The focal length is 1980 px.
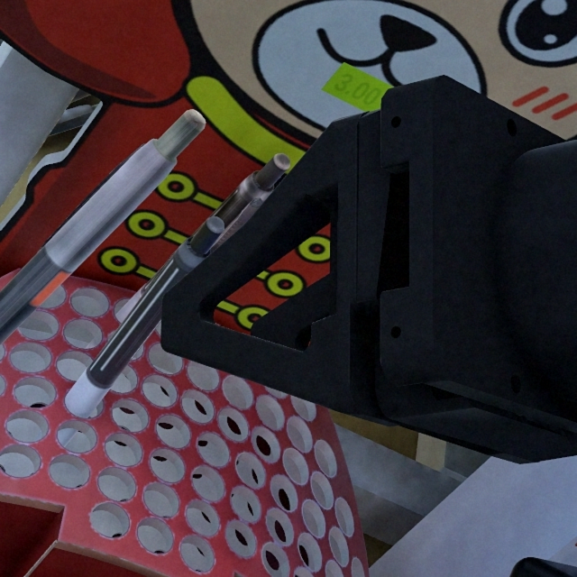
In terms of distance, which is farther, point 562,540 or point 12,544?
point 562,540

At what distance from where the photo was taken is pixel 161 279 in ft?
2.075

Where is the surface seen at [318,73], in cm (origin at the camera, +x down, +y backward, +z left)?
(-6.9, -63.5, -1.0)

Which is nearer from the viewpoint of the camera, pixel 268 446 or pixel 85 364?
pixel 85 364

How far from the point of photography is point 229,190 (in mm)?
679

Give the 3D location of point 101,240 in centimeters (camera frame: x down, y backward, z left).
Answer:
(-1.2, -50.9, 4.8)

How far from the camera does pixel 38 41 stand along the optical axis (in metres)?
0.635

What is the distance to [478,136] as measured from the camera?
419 mm

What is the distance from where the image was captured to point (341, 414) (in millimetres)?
983

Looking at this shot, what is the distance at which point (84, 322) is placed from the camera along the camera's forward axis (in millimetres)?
705

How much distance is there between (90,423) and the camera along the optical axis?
67.8cm

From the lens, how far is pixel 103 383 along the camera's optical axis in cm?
66.8

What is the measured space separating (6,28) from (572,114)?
184mm

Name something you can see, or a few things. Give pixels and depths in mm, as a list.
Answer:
- white grip dark pen (199, 251): 621 mm

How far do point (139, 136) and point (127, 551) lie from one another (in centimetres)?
13.8

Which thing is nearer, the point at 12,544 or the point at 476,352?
the point at 476,352

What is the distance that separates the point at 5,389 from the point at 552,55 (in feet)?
0.714

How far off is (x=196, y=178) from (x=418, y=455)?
33.0 cm
